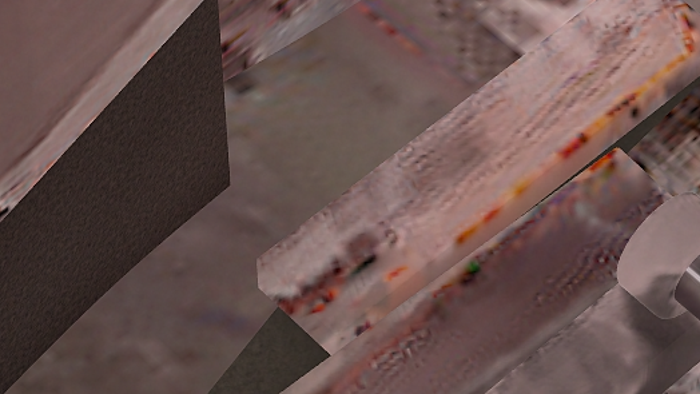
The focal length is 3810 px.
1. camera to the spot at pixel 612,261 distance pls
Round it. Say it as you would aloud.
one hundred seventy-eight centimetres
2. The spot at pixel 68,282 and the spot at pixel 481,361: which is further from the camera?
the spot at pixel 68,282
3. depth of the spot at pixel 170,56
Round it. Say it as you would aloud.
two hundred thirty-nine centimetres
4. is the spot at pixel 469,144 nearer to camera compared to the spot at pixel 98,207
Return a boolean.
true
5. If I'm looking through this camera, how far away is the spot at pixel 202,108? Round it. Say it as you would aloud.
two hundred forty-seven centimetres
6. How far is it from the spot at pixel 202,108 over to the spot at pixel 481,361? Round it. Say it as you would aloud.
seventy-five centimetres
